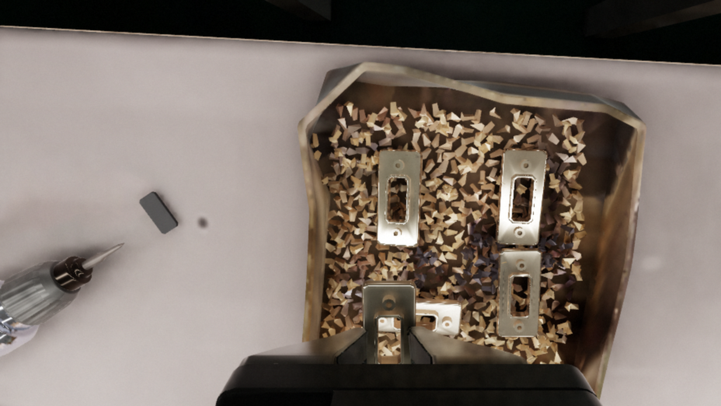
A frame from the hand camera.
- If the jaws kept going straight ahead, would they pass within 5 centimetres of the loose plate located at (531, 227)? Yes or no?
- no
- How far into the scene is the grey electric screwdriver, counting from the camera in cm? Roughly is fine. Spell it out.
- twenty-three centimetres
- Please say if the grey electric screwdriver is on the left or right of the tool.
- left
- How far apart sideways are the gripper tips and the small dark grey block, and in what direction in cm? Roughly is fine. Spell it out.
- left: ten centimetres
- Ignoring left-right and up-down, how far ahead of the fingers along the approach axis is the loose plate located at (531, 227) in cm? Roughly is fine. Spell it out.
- five centimetres
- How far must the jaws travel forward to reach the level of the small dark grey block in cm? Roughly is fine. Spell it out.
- six centimetres
